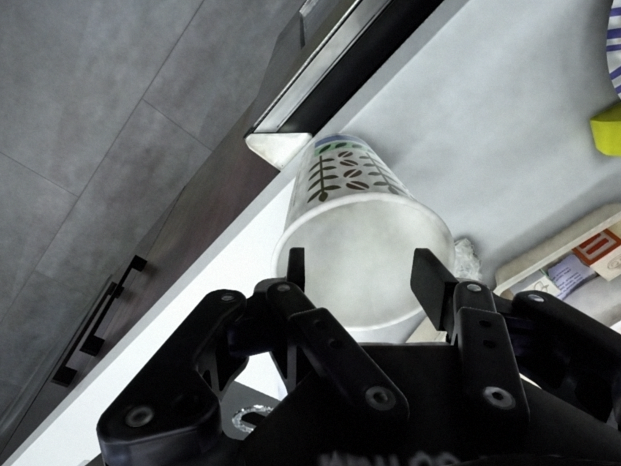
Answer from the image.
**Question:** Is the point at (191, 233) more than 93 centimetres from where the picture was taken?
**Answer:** No.

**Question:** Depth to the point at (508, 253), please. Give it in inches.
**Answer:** 12.5 inches.

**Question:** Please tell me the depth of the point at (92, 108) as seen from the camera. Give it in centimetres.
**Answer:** 105.1 centimetres.

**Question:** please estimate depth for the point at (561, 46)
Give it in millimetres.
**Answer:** 218 millimetres.

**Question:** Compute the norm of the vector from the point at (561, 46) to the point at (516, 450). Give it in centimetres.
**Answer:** 24.9 centimetres.

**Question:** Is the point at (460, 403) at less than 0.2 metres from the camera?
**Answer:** Yes.

